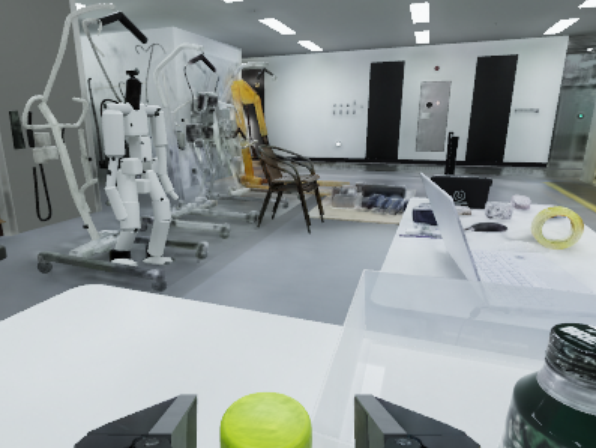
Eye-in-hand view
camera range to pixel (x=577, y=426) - 20.4 cm
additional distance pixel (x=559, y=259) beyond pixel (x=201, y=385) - 71.3 cm
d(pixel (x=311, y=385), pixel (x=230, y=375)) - 8.3 cm
